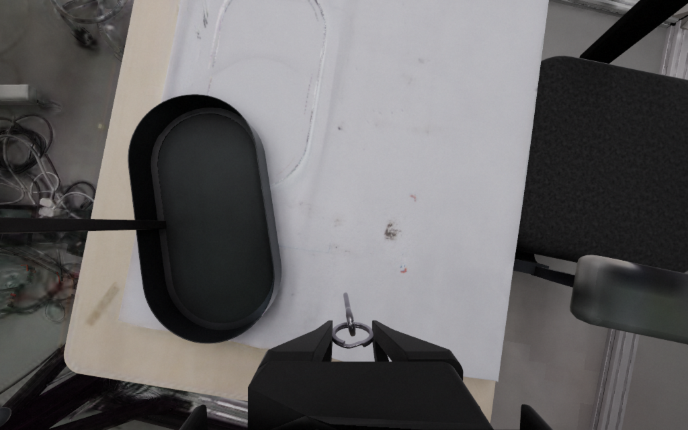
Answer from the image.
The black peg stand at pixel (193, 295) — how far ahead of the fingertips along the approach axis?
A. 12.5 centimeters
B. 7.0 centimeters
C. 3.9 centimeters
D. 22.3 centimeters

A. 12.5 centimeters

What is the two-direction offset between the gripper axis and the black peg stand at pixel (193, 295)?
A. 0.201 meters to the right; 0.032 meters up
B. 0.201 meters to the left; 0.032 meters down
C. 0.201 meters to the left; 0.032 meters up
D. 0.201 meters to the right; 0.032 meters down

B. 0.201 meters to the left; 0.032 meters down

